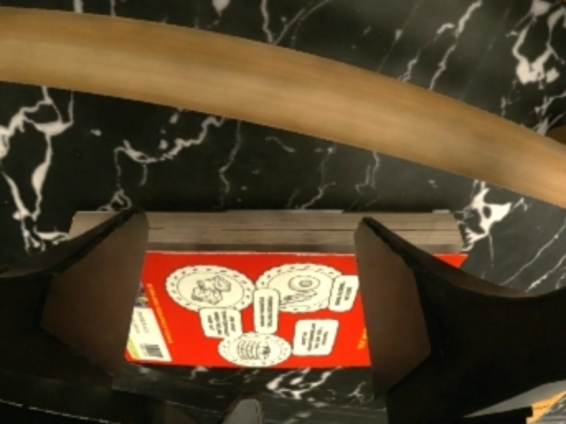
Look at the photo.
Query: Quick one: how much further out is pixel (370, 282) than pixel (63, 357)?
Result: About 49 millimeters.
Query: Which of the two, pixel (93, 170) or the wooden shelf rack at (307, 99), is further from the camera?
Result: Pixel (93, 170).
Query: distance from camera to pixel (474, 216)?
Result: About 211 millimeters.
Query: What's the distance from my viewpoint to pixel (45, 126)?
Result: About 168 millimeters.
